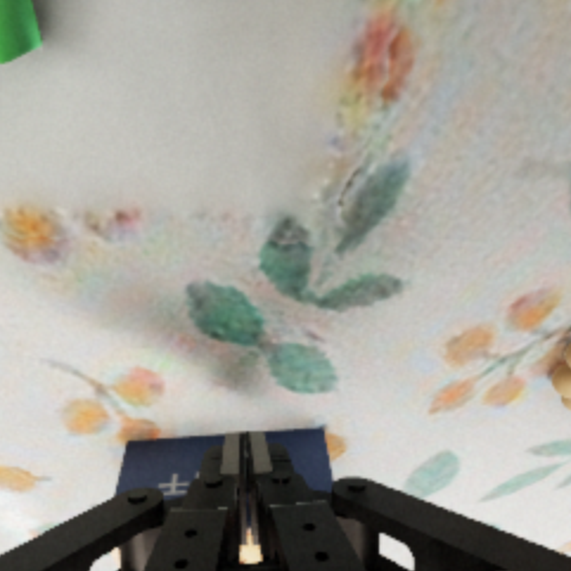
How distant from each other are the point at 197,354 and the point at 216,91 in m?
0.09

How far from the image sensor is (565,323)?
0.581 ft

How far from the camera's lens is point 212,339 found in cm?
15.7

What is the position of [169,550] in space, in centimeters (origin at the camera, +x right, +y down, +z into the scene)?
(-2.1, 4.7, 6.7)

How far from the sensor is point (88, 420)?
17.0 cm

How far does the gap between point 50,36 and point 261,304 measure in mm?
89

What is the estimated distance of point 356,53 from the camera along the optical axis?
0.392ft

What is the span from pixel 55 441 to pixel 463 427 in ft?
0.61

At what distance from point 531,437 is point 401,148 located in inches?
6.58

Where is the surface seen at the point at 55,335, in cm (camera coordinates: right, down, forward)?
(-8.2, 2.0, 14.6)

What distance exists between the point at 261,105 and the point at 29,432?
0.16 meters

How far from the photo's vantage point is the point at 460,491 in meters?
0.24

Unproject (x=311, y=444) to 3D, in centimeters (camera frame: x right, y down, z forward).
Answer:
(1.0, 7.2, 18.2)

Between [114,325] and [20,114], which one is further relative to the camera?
[114,325]

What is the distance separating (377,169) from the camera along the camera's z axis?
135 millimetres

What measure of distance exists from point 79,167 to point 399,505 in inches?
4.61

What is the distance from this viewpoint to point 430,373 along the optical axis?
0.597 ft

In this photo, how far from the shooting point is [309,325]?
0.525 ft

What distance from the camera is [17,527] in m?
0.20
